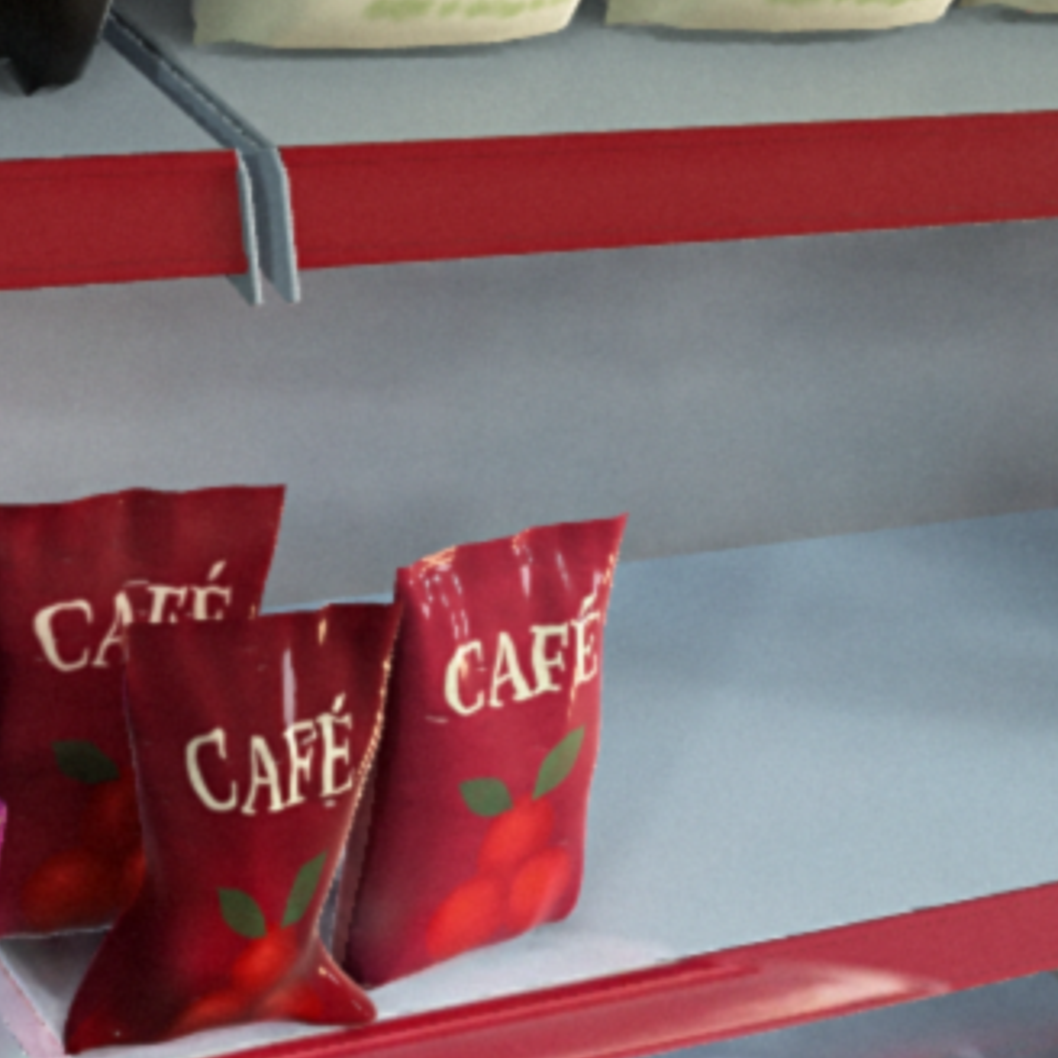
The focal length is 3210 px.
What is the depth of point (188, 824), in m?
1.173
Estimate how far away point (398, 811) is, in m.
1.242
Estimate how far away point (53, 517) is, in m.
1.205
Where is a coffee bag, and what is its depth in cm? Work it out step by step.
Location: (204, 740)
Endpoints: (219, 1028), (245, 619)
Apparent size = sqrt((245 - 219)^2 + (1028 - 619)^2) = 410 px
Actual size ≈ 15.8 cm
Depth = focal length * actual size / apparent size = 3210 * 15.8 / 410 = 123.7 cm
